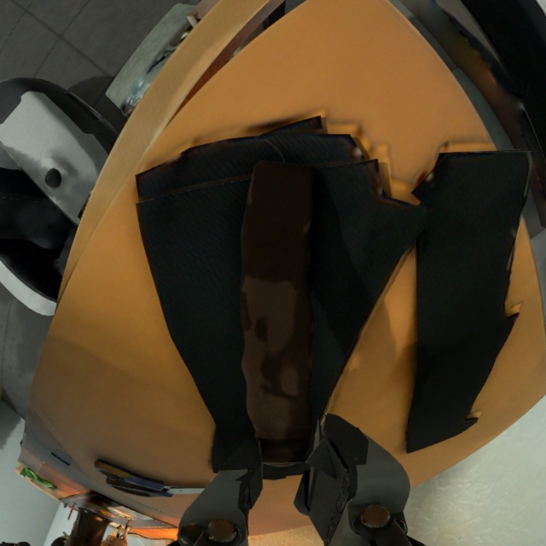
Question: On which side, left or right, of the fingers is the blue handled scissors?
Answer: Left

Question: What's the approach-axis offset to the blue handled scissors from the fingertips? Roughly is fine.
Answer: Approximately 3 inches

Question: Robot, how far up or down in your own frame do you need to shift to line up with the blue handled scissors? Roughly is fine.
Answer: 6 inches down

